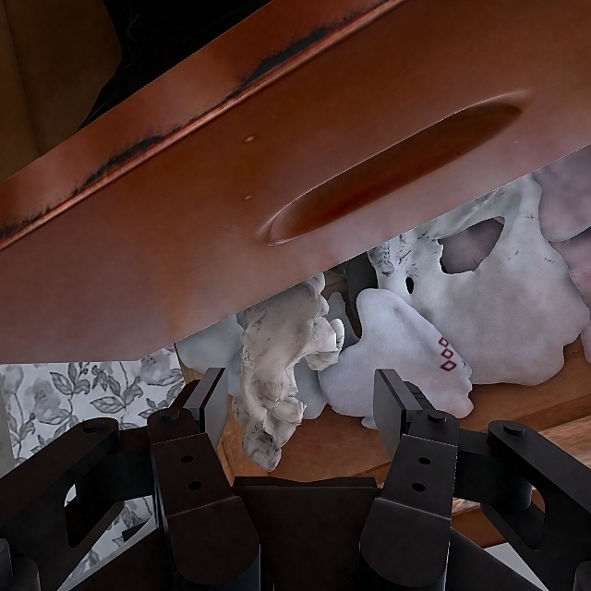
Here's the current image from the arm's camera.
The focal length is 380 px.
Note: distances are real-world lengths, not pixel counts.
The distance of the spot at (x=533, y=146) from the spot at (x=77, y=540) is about 0.214 m.
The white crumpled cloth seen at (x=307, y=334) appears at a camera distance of 0.231 m.
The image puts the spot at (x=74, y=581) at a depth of 0.356 m.
